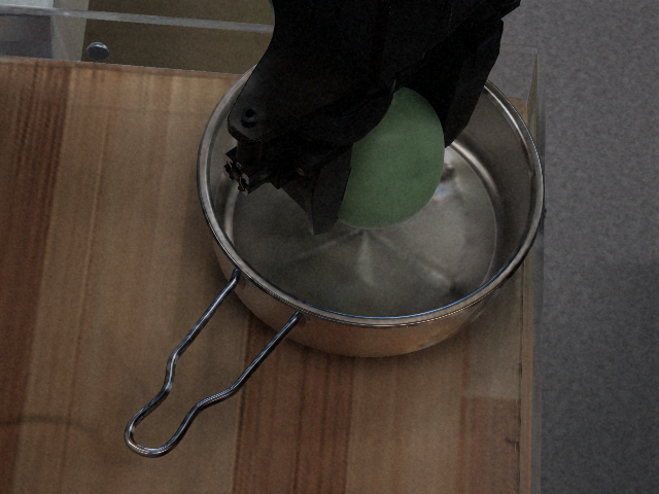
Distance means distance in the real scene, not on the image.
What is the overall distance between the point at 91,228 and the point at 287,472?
0.10m

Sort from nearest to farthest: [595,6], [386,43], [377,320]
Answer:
[386,43] → [377,320] → [595,6]

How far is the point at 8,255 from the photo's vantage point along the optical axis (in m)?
0.75

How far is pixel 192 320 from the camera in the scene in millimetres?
740

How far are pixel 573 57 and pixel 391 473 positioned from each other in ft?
2.42

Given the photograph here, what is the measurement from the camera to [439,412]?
2.390 feet

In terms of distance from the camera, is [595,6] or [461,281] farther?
[595,6]

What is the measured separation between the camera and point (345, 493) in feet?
2.34

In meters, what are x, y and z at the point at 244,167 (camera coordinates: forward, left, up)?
(0.675, 0.022, 0.020)

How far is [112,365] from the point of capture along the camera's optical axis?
0.73 metres

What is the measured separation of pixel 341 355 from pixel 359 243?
0.04 m

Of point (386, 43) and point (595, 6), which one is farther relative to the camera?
point (595, 6)

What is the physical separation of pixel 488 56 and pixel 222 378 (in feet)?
0.38

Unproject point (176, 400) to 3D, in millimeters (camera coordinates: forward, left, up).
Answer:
(726, 42, -42)

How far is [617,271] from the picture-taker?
135.9 centimetres

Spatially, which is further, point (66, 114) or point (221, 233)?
point (66, 114)

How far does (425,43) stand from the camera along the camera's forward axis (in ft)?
2.21

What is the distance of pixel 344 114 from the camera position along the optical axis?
689 millimetres

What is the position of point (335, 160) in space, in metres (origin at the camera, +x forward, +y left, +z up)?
(0.679, -0.001, 0.022)

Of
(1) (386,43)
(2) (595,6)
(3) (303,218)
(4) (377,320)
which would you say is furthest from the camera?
(2) (595,6)

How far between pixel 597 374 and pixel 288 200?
589 millimetres

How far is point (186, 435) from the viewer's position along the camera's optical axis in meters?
0.72
